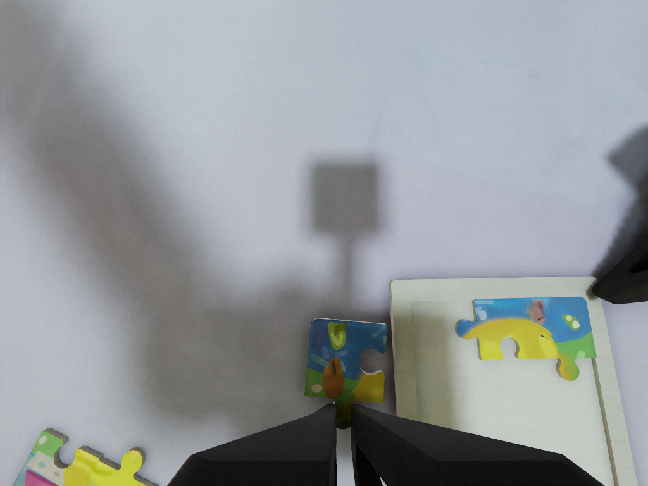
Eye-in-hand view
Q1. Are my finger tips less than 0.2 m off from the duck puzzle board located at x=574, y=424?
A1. yes

